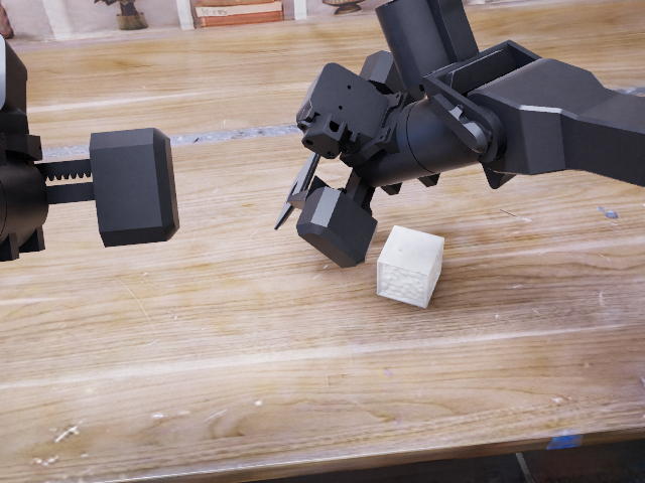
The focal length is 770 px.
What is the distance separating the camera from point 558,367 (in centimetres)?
72.9

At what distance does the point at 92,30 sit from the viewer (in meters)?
1.16

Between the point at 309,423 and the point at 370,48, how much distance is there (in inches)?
24.33

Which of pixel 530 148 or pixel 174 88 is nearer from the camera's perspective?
pixel 530 148

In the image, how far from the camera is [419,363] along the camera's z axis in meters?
0.74

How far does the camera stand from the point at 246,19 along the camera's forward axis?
1.18 m

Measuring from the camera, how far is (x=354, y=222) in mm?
597

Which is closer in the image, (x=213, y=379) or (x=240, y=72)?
(x=213, y=379)

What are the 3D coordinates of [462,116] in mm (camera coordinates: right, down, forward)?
(88, -79, 487)

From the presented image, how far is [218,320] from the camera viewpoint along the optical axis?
78.5cm

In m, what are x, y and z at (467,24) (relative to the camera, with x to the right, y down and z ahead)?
(0.097, -0.146, 0.519)

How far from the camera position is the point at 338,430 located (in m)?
0.69

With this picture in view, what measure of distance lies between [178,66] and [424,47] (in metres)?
0.66

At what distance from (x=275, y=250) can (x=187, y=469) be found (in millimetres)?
268

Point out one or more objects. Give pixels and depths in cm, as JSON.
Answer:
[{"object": "white cube", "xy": [405, 281], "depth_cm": 77.0}]

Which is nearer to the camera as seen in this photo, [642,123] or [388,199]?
[642,123]

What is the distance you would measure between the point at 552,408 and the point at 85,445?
0.42m

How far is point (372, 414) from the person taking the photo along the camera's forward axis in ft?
2.31
